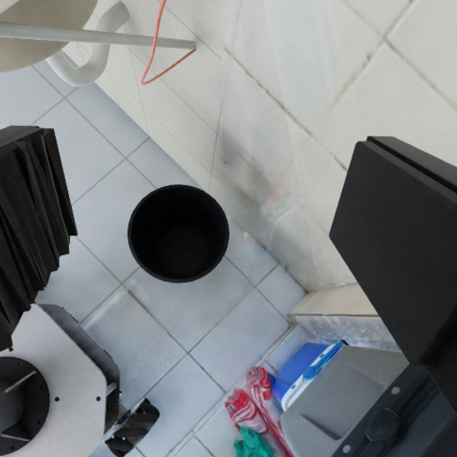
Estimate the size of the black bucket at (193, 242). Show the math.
Real size: about 31.0 cm
Edges: (143, 269), (213, 198)
Apparent size = sqrt((213 - 143)^2 + (269 - 198)^2) = 100 px
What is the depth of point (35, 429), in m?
0.809
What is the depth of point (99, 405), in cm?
83.6
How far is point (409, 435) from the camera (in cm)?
42.6
